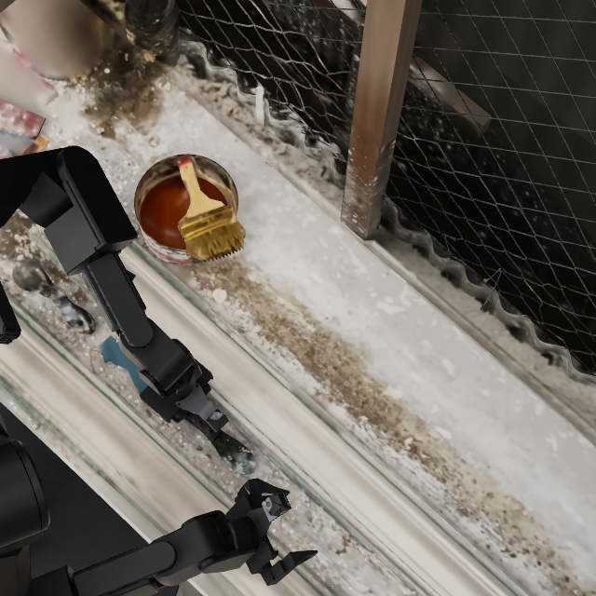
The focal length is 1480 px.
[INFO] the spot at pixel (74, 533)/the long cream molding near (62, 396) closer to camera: The long cream molding near (62, 396).
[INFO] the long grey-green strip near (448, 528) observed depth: 2.32 m.
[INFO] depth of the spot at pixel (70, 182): 2.17 m.
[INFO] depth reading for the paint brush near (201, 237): 2.39 m.
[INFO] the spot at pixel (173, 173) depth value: 2.48 m.
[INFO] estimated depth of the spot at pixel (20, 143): 2.52 m.
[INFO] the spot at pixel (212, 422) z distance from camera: 2.24 m.
